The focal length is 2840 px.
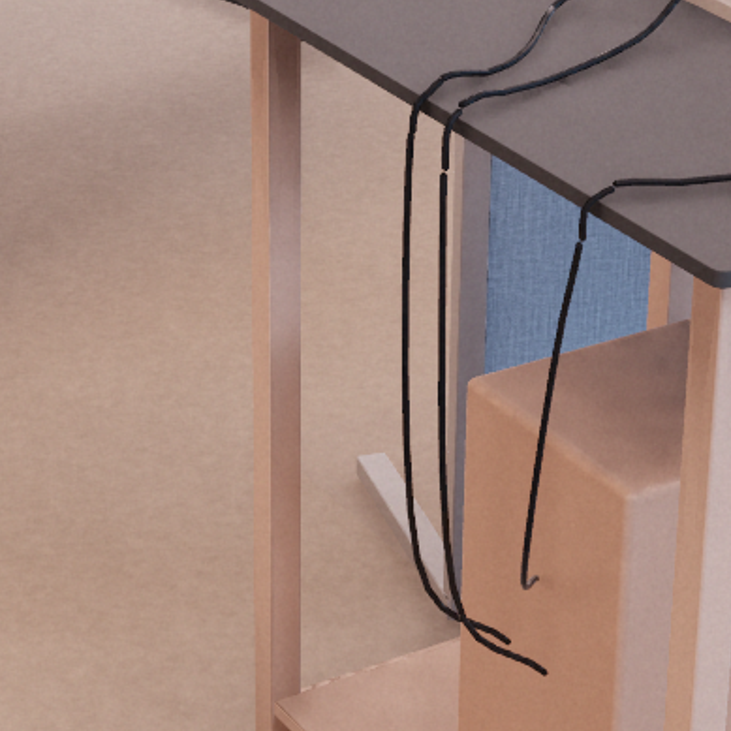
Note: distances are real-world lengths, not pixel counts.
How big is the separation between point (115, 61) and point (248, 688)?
1471 millimetres

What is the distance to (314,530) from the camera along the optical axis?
102.20 inches

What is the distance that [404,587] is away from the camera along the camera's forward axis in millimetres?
2511

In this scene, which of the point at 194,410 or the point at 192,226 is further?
the point at 192,226

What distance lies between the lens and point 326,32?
1722 mm

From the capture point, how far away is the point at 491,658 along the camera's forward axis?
1.795 meters

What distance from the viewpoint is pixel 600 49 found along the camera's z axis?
1.700 m

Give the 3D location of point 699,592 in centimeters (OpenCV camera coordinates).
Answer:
(17.8, 12.1, 152.5)

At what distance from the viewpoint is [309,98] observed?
3547mm

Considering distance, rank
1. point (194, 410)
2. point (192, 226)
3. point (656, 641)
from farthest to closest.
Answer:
point (192, 226) > point (194, 410) > point (656, 641)

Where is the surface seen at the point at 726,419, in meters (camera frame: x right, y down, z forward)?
(0.187, 0.028, 1.481)

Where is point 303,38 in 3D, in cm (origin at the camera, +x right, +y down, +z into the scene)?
(-3.8, -20.1, 173.5)

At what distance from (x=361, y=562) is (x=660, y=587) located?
0.907 m

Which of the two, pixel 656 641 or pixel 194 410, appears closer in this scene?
pixel 656 641

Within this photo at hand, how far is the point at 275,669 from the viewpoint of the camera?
202.0 centimetres

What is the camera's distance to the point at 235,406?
9.217 feet

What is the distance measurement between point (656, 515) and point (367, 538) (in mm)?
970

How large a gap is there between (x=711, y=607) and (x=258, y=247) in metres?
0.480

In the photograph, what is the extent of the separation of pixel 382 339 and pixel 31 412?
38.7 cm

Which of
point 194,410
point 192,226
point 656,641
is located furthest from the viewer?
point 192,226

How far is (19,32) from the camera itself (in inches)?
147.57

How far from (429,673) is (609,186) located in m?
0.657
